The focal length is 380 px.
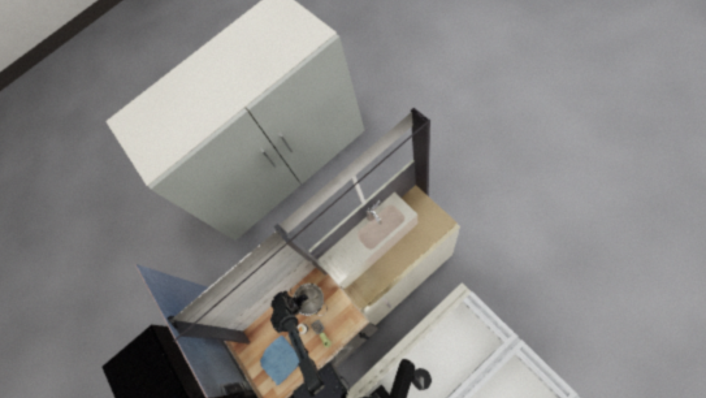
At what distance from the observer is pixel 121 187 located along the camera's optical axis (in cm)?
217.5

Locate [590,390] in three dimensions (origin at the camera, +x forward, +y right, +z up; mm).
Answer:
(1449, 870, -703)

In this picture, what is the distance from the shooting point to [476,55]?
6.856 feet

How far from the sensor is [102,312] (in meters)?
1.898

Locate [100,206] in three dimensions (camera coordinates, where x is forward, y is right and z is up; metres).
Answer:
(2.152, -1.469, -0.041)

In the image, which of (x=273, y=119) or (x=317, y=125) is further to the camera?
(x=317, y=125)

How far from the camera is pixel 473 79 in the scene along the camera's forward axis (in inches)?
80.08

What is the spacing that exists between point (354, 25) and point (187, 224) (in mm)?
1530

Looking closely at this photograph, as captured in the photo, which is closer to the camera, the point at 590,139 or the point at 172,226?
the point at 590,139

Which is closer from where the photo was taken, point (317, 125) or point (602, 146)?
point (317, 125)

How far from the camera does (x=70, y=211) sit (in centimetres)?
217.6

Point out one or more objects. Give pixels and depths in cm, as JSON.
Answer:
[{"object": "blue cloth", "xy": [280, 353], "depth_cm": 117.7}]

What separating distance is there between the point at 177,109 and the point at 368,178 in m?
0.935

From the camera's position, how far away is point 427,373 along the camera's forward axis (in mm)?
1132

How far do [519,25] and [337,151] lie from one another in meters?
1.225

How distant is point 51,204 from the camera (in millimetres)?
2220

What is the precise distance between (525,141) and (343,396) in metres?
1.521

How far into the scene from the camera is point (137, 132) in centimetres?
138.5
